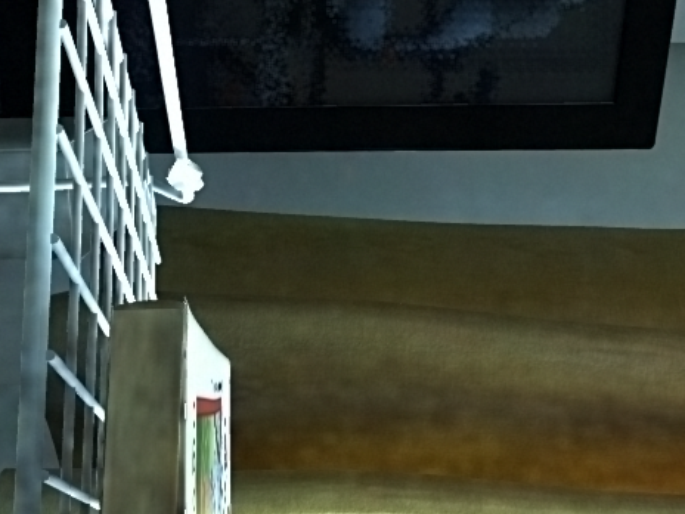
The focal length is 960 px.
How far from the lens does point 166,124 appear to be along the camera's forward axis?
921mm

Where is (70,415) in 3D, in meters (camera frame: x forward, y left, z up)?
(0.230, 0.068, -0.039)

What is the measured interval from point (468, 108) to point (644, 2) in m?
0.170

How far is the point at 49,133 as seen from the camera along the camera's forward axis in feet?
0.725

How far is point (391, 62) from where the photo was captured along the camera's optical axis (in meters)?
0.920

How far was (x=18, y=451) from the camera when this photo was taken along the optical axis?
0.197 m

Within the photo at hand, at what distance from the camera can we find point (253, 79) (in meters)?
0.920

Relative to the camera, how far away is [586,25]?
91.6cm

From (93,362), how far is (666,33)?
77.2cm

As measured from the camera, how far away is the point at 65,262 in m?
0.226

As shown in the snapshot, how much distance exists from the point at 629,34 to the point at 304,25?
0.943 feet

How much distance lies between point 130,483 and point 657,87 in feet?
2.886

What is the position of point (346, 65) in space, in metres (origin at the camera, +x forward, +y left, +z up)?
(0.919, -0.001, 0.174)

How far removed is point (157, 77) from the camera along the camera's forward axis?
917mm
